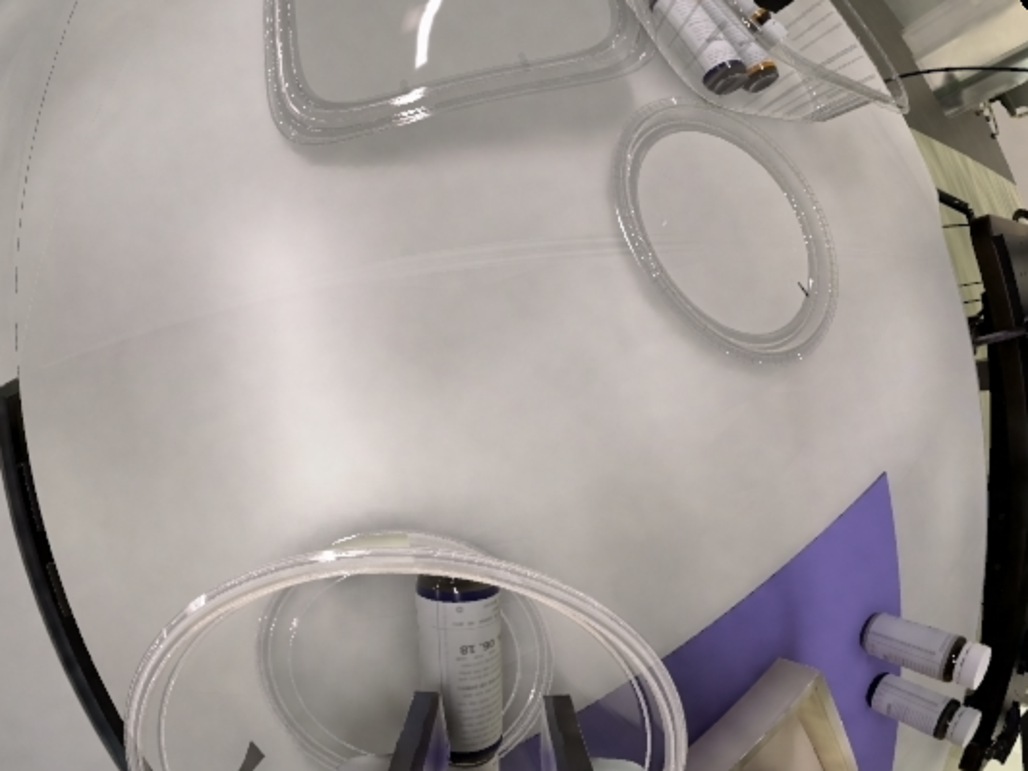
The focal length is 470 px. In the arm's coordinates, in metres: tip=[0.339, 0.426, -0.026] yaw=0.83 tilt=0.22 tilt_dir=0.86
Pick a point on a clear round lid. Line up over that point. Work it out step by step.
Clear round lid: pixel (719, 178)
Spot straight below the gripper: (487, 701)
Offset right in the image ≈ 0.103 m
Offset up in the image ≈ 0.187 m
Image right, in the arm's axes = (cos(yaw), sin(yaw)) = (cos(0.83), sin(0.83)) = (0.675, 0.738)
Image up, in the arm's axes = (-sin(yaw), cos(yaw)) = (-0.738, 0.675)
Move = offset right × image right + offset up × image up = 0.103 × (0.675, 0.738) + 0.187 × (-0.738, 0.675) = (-0.068, 0.202) m
New position = tip + move = (0.339, 0.426) + (-0.068, 0.202) = (0.271, 0.628) m
Distance to move = √((-0.068)² + 0.202²) = 0.213 m
Already lined up (within 0.02 m)? 0.213 ≥ 0.02, so no
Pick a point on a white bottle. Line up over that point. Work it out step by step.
White bottle: pixel (897, 706)
Spot straight below the gripper: (487, 701)
Offset right in the image ≈ 0.234 m
Offset up in the image ≈ -0.076 m
Image right, in the arm's axes = (cos(yaw), sin(yaw)) = (cos(0.83), sin(0.83)) = (0.675, 0.738)
Image up, in the arm's axes = (-sin(yaw), cos(yaw)) = (-0.738, 0.675)
Move = offset right × image right + offset up × image up = 0.234 × (0.675, 0.738) + (-0.076) × (-0.738, 0.675) = (0.214, 0.121) m
New position = tip + move = (0.339, 0.426) + (0.214, 0.121) = (0.553, 0.547) m
Distance to move = √(0.214² + 0.121²) = 0.246 m
Already lined up (within 0.02 m)? 0.246 ≥ 0.02, so no
